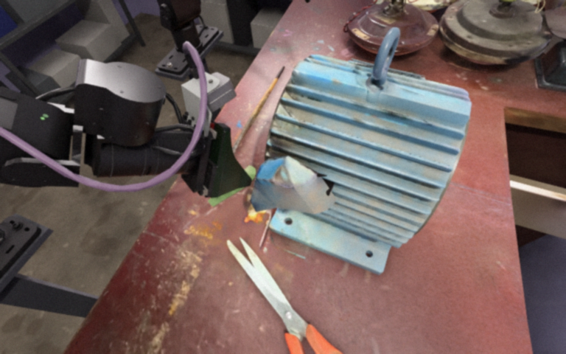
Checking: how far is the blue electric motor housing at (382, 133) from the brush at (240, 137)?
12.7 in

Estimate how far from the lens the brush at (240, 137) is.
21.2 in

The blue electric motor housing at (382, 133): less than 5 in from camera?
No

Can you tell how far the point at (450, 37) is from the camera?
24.0 in

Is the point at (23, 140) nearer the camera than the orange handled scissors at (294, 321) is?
Yes

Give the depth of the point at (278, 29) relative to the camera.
29.9 in

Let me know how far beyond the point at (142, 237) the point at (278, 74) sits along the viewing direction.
7.7 in

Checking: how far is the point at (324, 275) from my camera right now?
16.0 in

